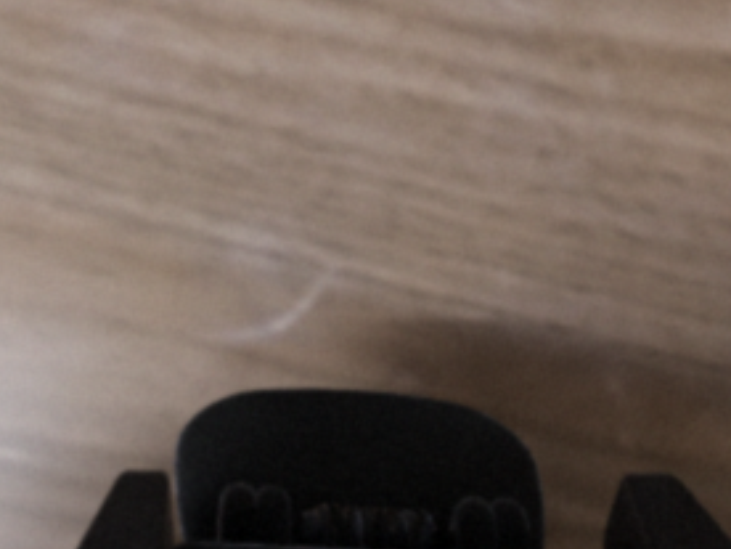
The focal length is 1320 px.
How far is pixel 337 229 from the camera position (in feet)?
0.618

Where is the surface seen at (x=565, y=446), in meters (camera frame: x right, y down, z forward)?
(0.028, 0.025, 0.191)

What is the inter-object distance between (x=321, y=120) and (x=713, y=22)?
0.057 metres

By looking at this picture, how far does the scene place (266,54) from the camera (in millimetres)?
187

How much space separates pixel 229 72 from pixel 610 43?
0.054 meters

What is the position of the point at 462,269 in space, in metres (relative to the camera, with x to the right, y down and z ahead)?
(0.014, -0.001, 0.190)

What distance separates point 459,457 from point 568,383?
0.059 meters

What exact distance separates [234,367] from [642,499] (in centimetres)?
9.1

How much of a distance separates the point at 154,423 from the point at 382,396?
0.182 ft

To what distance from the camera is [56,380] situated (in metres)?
0.185

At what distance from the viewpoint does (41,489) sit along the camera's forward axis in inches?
7.30

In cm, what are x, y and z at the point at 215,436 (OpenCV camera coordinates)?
(-1.5, 1.6, 13.3)

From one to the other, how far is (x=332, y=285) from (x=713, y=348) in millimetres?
55

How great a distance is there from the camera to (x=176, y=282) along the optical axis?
0.612ft

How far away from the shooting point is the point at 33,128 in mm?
185

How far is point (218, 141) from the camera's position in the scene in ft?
0.612

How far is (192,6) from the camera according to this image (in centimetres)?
18.6

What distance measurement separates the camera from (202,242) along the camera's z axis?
187mm
